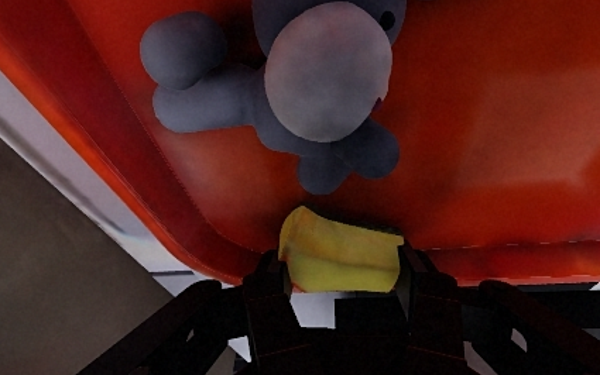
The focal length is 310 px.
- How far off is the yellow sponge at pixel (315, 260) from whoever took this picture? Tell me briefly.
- The yellow sponge at pixel (315, 260) sits about 128mm away.
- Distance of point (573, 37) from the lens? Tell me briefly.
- About 84mm from the camera.
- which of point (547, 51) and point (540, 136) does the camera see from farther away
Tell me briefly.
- That's point (540, 136).
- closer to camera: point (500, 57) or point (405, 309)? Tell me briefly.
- Point (500, 57), it seems.
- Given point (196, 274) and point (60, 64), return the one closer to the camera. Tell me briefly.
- Point (60, 64), by the look of it.
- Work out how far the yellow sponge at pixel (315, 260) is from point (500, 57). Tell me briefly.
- approx 93mm
